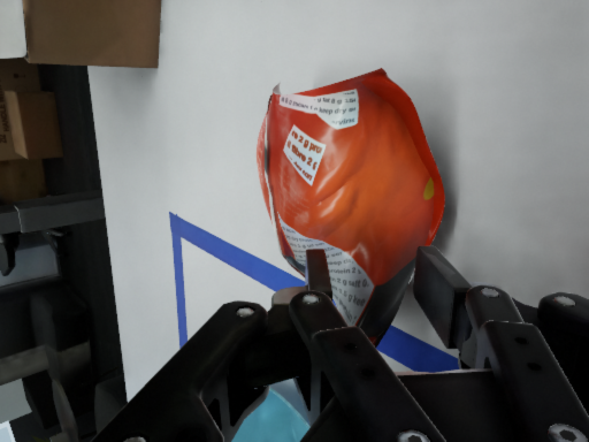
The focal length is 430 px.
Operator: How much more remote from the camera is point column 398, row 25 than point column 104, row 437? [meters]
Robot: Point column 398, row 25 sits 0.161 metres further back.
Operator: Is point column 486, row 73 nearer the camera than point column 442, row 225, or is it the reverse?
Robot: I'd say point column 486, row 73.
Operator: Which object has the greater depth, point column 566, row 373 or point column 120, row 25?
Robot: My answer is point column 120, row 25.
